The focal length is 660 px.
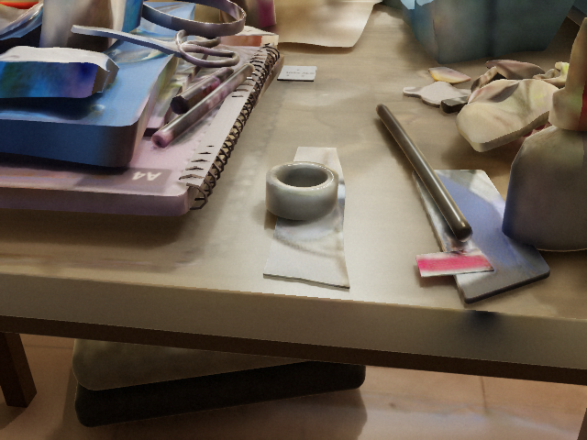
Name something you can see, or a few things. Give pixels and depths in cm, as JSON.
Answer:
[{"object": "white paper strip", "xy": [314, 261], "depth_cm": 28.7}, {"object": "thin circular band", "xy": [148, 15], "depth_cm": 42.6}, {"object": "tape roll", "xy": [309, 193], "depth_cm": 30.9}, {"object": "scissors", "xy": [140, 40], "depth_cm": 38.3}]

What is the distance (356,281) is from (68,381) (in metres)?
1.09

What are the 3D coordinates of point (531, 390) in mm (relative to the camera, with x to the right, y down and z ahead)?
(431, 308, 1198)

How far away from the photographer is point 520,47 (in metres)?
0.54

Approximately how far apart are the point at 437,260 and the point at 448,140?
0.14 meters

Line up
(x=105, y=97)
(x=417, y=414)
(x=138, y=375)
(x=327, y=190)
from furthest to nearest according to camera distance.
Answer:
(x=417, y=414) → (x=138, y=375) → (x=105, y=97) → (x=327, y=190)

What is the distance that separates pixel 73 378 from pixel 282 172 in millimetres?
1050

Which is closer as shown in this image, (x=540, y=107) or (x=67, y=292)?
(x=67, y=292)

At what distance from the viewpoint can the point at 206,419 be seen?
45.37 inches

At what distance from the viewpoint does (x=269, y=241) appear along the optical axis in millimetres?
305

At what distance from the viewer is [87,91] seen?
0.32 m

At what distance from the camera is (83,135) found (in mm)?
315

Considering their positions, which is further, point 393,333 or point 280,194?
point 280,194

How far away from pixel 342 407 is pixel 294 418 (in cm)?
8.8

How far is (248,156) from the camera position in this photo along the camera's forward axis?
383 millimetres

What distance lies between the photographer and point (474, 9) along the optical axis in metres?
0.50

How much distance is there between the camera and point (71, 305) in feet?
0.96

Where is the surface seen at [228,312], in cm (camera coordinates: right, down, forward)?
(-2.7, 3.9, 27.9)
